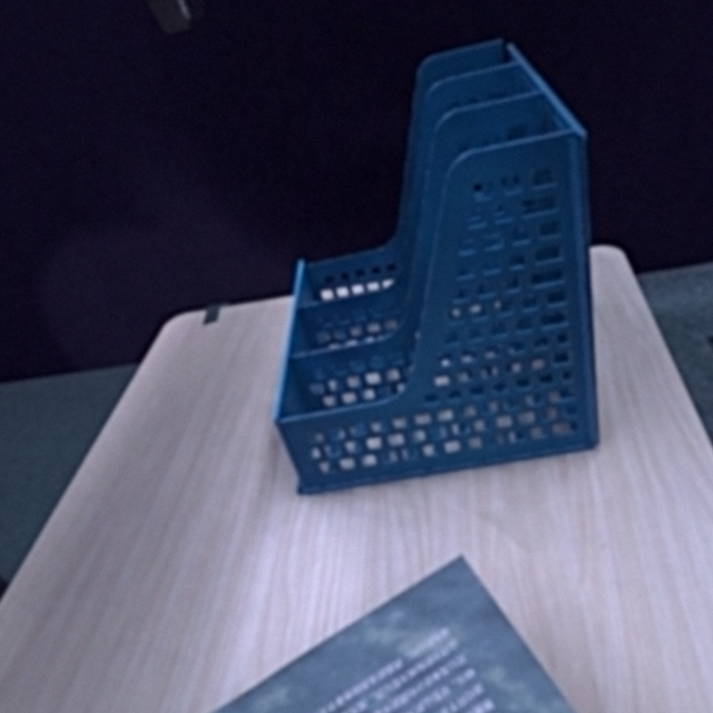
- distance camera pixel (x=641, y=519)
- 47.2 cm
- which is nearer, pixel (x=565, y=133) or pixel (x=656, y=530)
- pixel (x=565, y=133)
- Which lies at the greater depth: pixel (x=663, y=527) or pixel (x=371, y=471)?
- pixel (x=371, y=471)
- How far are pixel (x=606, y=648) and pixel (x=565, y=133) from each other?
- 32.1 cm
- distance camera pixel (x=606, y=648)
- 41.2 cm
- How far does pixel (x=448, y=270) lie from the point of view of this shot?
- 43.0 cm
